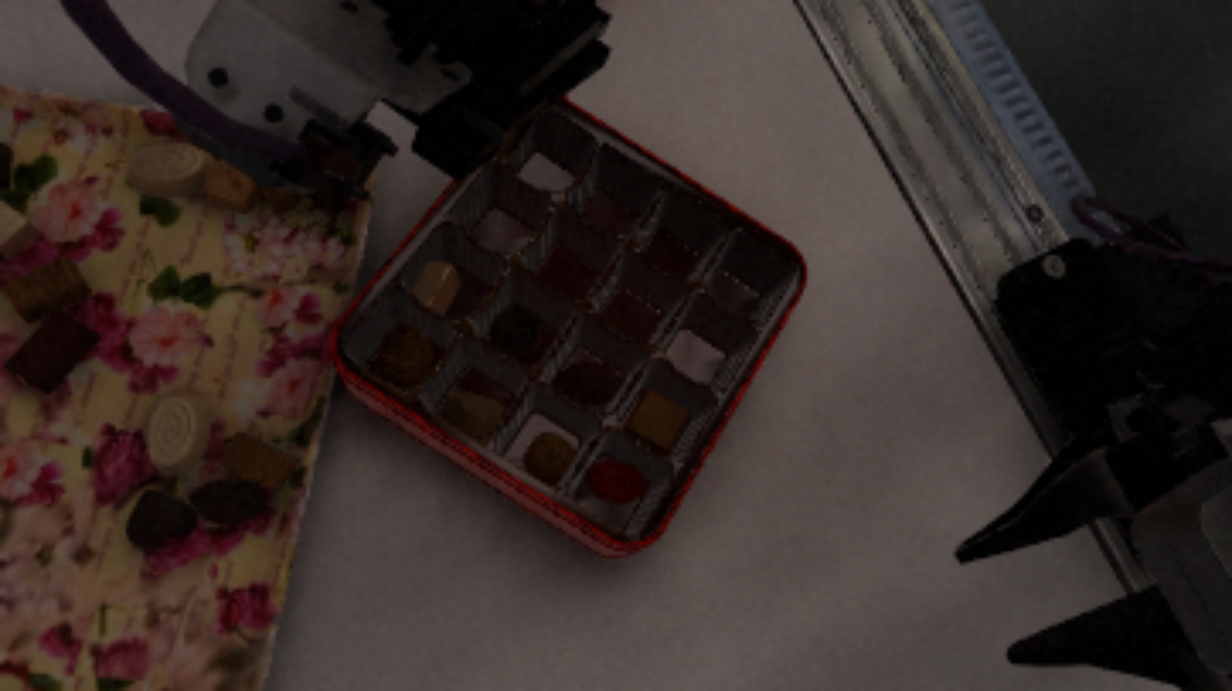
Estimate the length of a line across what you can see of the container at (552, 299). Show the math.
Real span ≈ 18.1 cm
Edges: (425, 218), (727, 412)
Span in pixels = √((727 - 425)² + (412 - 218)²) = 359 px
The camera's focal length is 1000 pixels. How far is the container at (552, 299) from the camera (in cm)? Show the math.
Depth = focal length · real span / span in pixels = 1000 · 18.1 / 359 = 50.4 cm
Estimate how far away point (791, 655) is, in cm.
52.5
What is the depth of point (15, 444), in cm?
47.3
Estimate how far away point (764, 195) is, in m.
0.613
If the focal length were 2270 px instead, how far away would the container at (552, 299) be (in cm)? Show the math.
Depth = focal length · real span / span in pixels = 2270 · 18.1 / 359 = 114.4 cm
